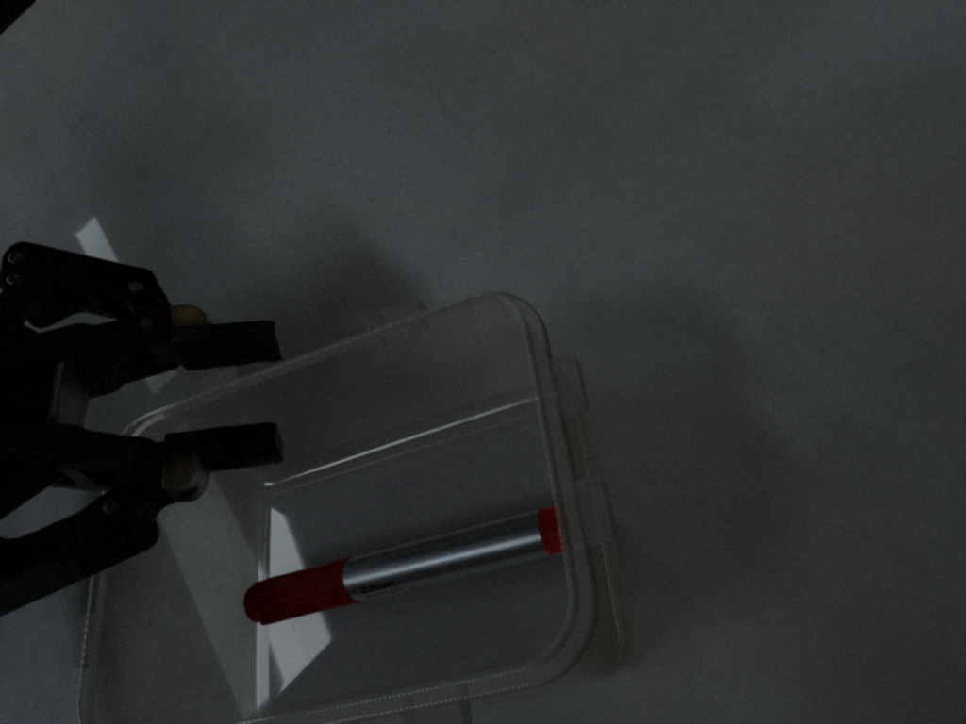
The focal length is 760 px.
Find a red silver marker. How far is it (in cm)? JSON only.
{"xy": [417, 563], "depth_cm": 27.9}
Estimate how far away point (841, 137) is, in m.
0.302
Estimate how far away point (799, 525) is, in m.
0.251
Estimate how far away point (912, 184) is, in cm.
28.2
